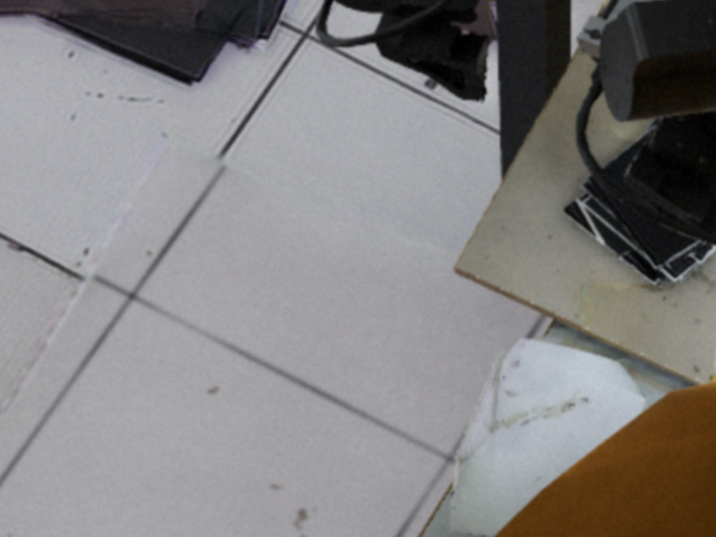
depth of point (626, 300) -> 2.34 meters.
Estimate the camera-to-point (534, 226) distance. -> 2.37 meters.
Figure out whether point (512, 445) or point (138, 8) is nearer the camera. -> Point (512, 445).
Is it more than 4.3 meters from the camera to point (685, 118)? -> Nope.
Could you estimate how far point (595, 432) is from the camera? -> 2.22 meters.
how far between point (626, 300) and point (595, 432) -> 0.15 meters.
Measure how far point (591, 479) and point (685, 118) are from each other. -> 0.24 meters.
